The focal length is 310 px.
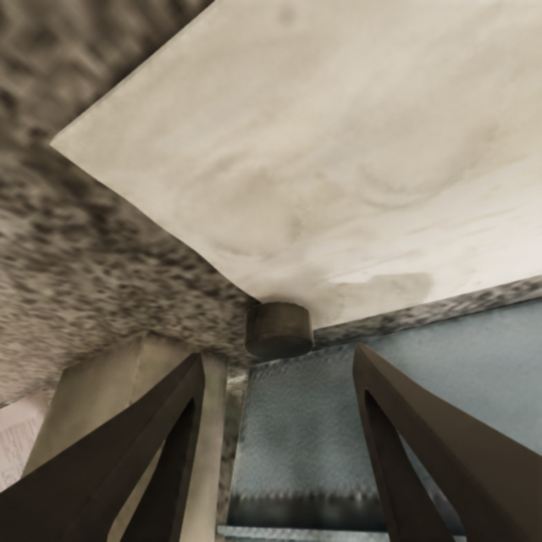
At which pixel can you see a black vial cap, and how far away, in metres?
(280, 325), 0.105 metres

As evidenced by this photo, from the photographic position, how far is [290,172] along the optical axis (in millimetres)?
65

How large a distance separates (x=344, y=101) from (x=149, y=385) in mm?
123

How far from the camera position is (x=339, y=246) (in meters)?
0.085

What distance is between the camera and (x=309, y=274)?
3.81 inches

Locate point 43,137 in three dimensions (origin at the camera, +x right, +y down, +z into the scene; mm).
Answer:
(-44, -26, 60)

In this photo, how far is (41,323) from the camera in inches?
5.04

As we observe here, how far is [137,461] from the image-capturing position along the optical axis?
0.063 meters

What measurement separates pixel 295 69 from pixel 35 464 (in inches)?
7.35

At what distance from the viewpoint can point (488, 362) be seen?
0.373ft

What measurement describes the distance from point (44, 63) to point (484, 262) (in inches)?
4.50

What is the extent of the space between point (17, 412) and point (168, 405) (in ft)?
0.750

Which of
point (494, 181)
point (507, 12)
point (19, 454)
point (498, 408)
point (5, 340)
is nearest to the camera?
point (507, 12)

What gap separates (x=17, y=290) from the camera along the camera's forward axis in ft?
0.349

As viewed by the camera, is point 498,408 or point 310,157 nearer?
point 310,157

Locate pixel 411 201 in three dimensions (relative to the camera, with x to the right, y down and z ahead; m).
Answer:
(0.032, -0.016, 0.072)

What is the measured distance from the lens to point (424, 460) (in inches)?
2.40

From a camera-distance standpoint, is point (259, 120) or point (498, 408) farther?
point (498, 408)
